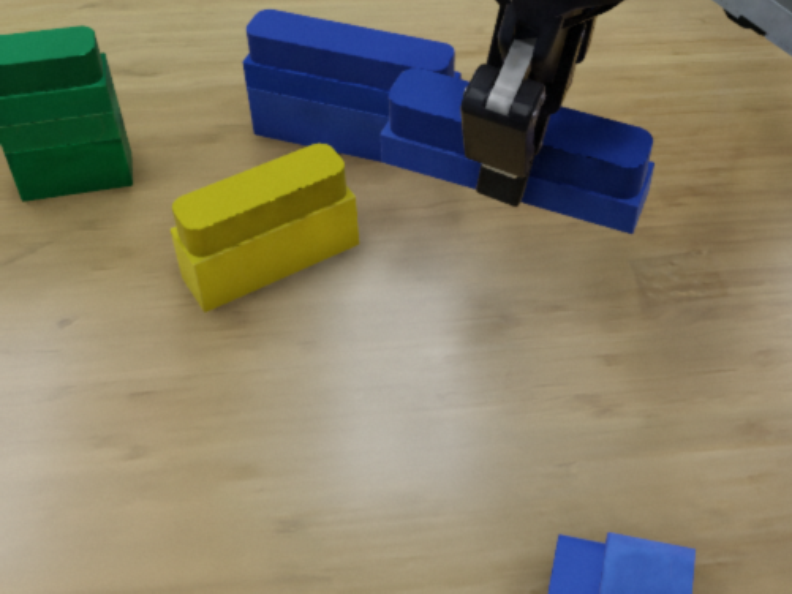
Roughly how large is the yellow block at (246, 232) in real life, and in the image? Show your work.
Physical size ≈ 9.8 cm
Edges: (177, 260), (351, 191)
Size in pixels = √((351 − 177)² + (260 − 191)²) = 187 px
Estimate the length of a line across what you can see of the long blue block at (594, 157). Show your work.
Physical size ≈ 4.9 cm
Edges: (578, 219), (606, 118)
Size in pixels = √((606 − 578)² + (219 − 118)²) = 105 px
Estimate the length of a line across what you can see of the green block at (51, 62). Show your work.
Physical size ≈ 4.8 cm
Edges: (47, 30), (58, 118)
Size in pixels = √((58 − 47)² + (118 − 30)²) = 89 px
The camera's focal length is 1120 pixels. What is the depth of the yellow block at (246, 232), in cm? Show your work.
Distance from the camera = focal length × physical size ÷ size in pixels = 1120 × 9.8 ÷ 187 = 58.7 cm
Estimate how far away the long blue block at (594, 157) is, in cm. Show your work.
Distance from the camera = focal length × physical size ÷ size in pixels = 1120 × 4.9 ÷ 105 = 52.3 cm
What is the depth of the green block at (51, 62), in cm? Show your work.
Distance from the camera = focal length × physical size ÷ size in pixels = 1120 × 4.8 ÷ 89 = 60.4 cm
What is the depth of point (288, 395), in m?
0.56
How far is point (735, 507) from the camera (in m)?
0.52
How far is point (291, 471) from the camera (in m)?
0.53
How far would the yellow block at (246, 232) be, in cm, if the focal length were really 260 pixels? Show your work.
Distance from the camera = focal length × physical size ÷ size in pixels = 260 × 9.8 ÷ 187 = 13.6 cm
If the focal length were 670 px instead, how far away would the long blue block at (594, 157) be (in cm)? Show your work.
Distance from the camera = focal length × physical size ÷ size in pixels = 670 × 4.9 ÷ 105 = 31.3 cm
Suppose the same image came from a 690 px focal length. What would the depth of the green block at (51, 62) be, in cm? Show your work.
Distance from the camera = focal length × physical size ÷ size in pixels = 690 × 4.8 ÷ 89 = 37.2 cm
